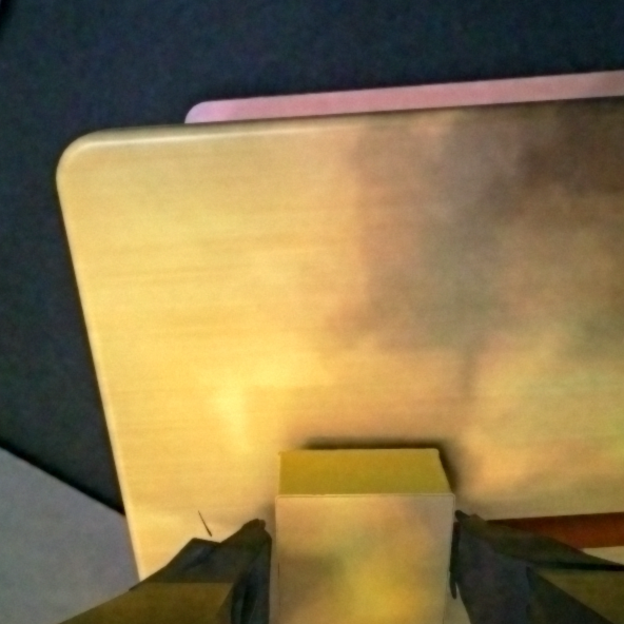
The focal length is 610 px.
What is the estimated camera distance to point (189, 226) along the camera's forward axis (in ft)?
0.293

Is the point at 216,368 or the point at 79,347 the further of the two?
the point at 79,347

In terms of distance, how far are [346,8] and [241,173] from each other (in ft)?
0.383

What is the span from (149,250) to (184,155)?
0.050 feet

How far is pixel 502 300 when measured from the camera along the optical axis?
9.5 cm

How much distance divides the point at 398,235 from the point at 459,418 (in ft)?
0.110

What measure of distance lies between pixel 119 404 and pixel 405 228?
5.4cm

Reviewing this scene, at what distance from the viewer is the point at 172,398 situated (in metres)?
0.100

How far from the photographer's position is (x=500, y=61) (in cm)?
18.4

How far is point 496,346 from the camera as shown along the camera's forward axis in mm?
97

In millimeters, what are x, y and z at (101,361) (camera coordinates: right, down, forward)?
(-34, 8, 97)

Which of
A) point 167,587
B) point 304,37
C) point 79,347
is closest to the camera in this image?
point 167,587

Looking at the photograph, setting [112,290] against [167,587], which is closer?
[167,587]

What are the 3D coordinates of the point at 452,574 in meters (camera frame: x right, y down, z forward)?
(0.022, 0.041, 0.097)

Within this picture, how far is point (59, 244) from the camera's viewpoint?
20.3 cm

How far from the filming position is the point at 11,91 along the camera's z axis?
0.185 metres

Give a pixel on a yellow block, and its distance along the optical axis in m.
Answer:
[352, 533], 0.085 m

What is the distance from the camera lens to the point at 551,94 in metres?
0.177
